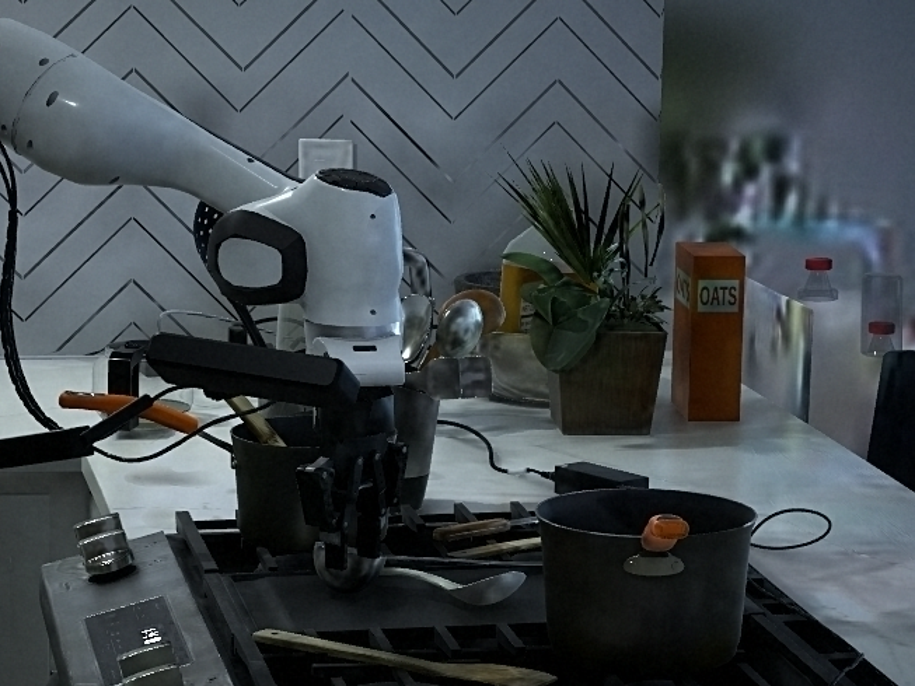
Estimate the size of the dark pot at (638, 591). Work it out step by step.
Actual size ≈ 17.5 cm
Edges: (543, 581), (746, 581)
Size in pixels = 746 - 543 = 203 px
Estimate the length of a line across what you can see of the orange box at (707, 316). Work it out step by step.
Actual size ≈ 23.3 cm
Edges: (705, 421), (710, 242)
Size in pixels = √((710 - 705)² + (421 - 242)²) = 179 px
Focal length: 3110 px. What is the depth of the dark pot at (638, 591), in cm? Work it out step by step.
Distance from the camera = focal length · actual size / size in pixels = 3110 · 17.5 / 203 = 268.1 cm
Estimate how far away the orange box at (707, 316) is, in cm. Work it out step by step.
Distance from the camera = focal length · actual size / size in pixels = 3110 · 23.3 / 179 = 404.8 cm
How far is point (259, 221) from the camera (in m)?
2.745
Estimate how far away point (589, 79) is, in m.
4.430
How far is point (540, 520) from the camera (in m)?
2.676
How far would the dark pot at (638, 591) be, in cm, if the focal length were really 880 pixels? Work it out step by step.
Distance from the camera = focal length · actual size / size in pixels = 880 · 17.5 / 203 = 75.9 cm
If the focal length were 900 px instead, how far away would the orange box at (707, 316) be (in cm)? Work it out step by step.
Distance from the camera = focal length · actual size / size in pixels = 900 · 23.3 / 179 = 117.2 cm
